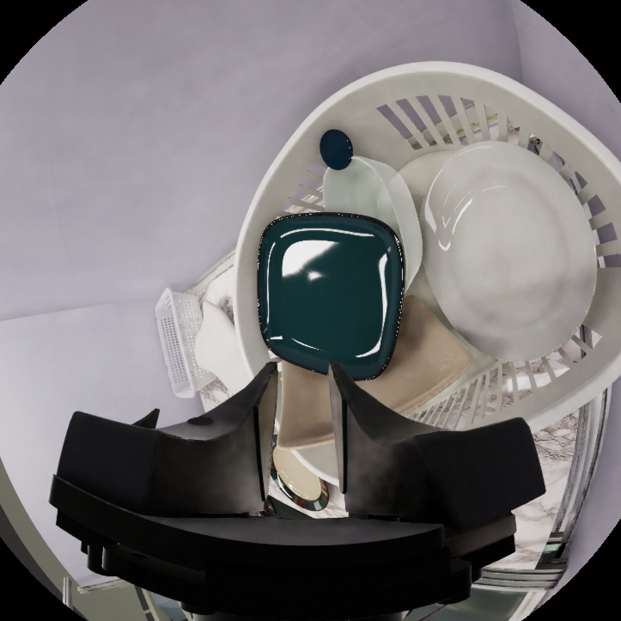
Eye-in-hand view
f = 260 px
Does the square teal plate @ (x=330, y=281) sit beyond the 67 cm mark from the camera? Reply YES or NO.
NO.

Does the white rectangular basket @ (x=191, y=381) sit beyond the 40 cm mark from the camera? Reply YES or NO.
YES.

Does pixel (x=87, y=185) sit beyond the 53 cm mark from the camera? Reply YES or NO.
NO.

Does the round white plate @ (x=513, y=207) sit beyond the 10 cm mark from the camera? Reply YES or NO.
YES.

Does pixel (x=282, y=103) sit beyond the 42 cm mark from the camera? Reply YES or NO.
NO.

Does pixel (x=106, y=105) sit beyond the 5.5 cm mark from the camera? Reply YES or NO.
YES.

